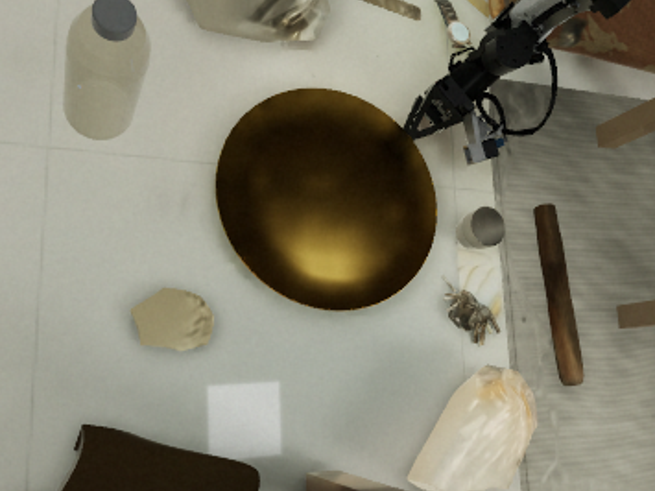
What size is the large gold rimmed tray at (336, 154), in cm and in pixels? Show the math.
True size ~ 33.1 cm
Edges: (326, 89), (326, 310)
Apparent size = 310 - 89 = 221 px
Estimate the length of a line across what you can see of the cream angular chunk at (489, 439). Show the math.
True size ~ 13.2 cm
Edges: (441, 415), (523, 457)
Apparent size = sqrt((523 - 441)**2 + (457 - 415)**2) = 92 px
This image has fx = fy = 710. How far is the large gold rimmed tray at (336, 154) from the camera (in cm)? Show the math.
Depth = focal length * true size / apparent size = 710 * 33.1 / 221 = 106.3 cm
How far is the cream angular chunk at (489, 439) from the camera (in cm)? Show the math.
Depth = focal length * true size / apparent size = 710 * 13.2 / 92 = 101.9 cm
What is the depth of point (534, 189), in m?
1.212
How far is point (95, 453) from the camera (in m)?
0.809
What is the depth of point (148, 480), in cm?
79.9
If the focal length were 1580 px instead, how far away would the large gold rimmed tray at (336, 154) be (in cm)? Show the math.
Depth = focal length * true size / apparent size = 1580 * 33.1 / 221 = 236.6 cm
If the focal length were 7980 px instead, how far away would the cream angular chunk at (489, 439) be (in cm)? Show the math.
Depth = focal length * true size / apparent size = 7980 * 13.2 / 92 = 1145.0 cm
